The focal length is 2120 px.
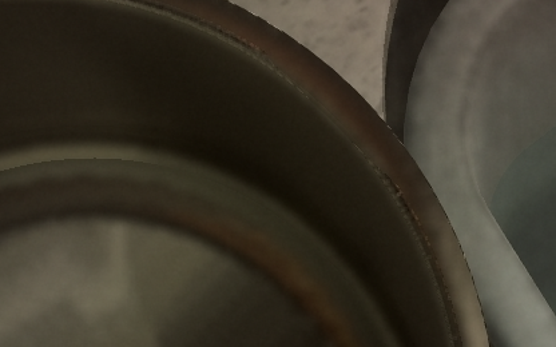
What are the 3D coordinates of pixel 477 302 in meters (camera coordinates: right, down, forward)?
(0.034, 0.022, 0.365)

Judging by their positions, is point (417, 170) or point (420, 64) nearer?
point (417, 170)

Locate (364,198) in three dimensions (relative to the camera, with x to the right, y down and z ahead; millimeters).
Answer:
(17, 5, 408)

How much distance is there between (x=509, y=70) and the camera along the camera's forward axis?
0.562m

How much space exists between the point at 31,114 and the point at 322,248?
0.071 m

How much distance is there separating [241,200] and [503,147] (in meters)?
0.151

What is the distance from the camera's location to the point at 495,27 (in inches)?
20.95

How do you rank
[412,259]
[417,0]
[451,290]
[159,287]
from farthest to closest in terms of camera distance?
[417,0], [159,287], [412,259], [451,290]

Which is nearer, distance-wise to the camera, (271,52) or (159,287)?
(271,52)

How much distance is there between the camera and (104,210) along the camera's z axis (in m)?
0.483

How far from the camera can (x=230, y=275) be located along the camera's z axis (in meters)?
0.478

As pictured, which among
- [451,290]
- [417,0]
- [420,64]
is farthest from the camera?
[417,0]

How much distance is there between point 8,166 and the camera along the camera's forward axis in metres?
0.480

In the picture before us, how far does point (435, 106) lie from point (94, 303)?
0.343 feet

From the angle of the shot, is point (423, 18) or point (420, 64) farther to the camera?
point (423, 18)

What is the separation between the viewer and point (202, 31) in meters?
0.382

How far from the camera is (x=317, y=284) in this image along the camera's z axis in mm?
475

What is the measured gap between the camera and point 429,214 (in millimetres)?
370

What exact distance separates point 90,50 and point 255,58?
50mm

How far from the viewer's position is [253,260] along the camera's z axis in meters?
0.478

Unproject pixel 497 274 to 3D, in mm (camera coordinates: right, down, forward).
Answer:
(53, 25, 515)

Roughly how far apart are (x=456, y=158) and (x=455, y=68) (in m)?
0.023
